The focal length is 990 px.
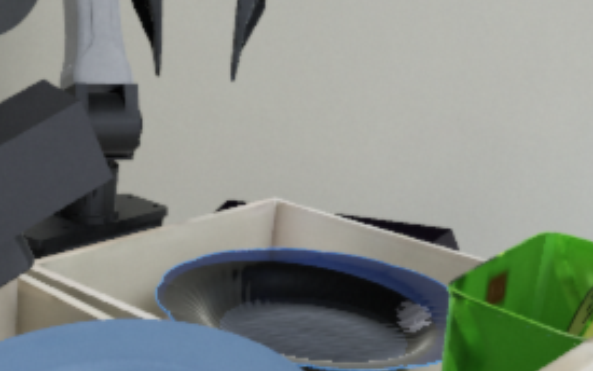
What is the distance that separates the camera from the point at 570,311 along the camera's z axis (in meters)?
0.661

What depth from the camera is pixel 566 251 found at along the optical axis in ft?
2.167

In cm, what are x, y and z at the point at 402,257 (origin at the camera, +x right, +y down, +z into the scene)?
(9.1, 6.3, 87.4)

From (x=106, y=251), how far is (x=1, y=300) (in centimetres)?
11.0

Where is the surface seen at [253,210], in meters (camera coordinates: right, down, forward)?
(-0.039, 0.023, 0.908)

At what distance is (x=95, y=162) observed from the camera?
0.874 feet

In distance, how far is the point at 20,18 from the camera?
0.258 metres

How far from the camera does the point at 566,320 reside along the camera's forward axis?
663 mm

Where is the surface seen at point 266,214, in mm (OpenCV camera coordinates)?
(-28, 27, 928)

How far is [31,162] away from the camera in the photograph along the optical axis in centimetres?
25.5

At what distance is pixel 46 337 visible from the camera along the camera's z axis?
0.590 metres

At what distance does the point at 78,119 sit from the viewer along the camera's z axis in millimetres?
259

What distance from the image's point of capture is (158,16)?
27.72 inches

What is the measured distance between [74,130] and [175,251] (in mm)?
572
